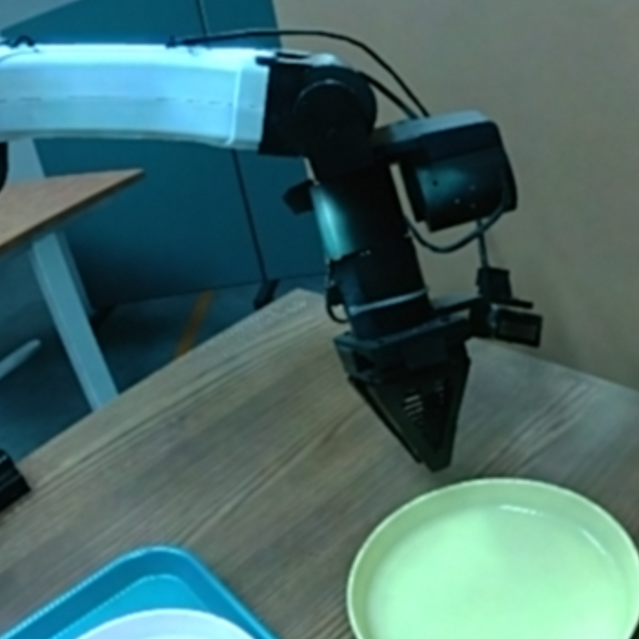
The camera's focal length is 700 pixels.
depth check: the spot at (343, 113) beyond the spot at (434, 510)?
Answer:
No.
Is the spot at (463, 279) nearer the camera than the spot at (135, 111) is?
Answer:
No.
Checking: how far is the spot at (528, 463) from my camera right now? I need it in meters. No need to be exact.
Answer:
0.51 m.
Compute the depth of the spot at (91, 394) in camera coordinates. I need it in meters. No need to be exact.
Answer:
1.84 m.
